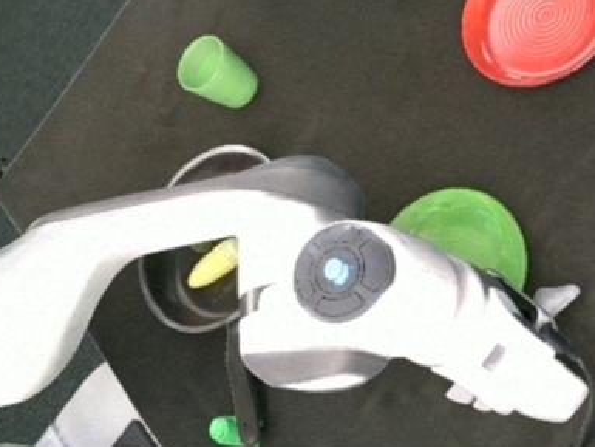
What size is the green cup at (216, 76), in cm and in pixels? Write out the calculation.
Physical span ~ 10.0 cm
Edges: (187, 49), (245, 104)
Apparent span = sqrt((245 - 187)**2 + (104 - 49)**2) = 80 px
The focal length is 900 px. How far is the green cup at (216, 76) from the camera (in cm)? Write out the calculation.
Depth = focal length * physical span / apparent span = 900 * 10.0 / 80 = 112.5 cm
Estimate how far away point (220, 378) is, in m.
1.086
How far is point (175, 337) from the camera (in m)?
1.142
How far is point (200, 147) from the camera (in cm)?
121.9
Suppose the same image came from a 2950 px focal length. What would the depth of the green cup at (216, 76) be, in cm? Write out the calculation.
Depth = focal length * physical span / apparent span = 2950 * 10.0 / 80 = 368.8 cm
